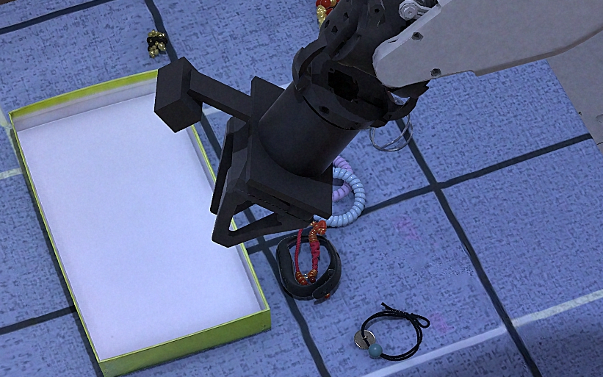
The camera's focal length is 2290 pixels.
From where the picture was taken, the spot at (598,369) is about 1.97 m away.
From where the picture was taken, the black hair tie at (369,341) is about 1.98 m away.
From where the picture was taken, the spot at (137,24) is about 2.19 m away.
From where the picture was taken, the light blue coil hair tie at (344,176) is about 2.07 m away.
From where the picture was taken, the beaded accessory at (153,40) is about 2.16 m away.
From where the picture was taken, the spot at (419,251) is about 2.04 m away.
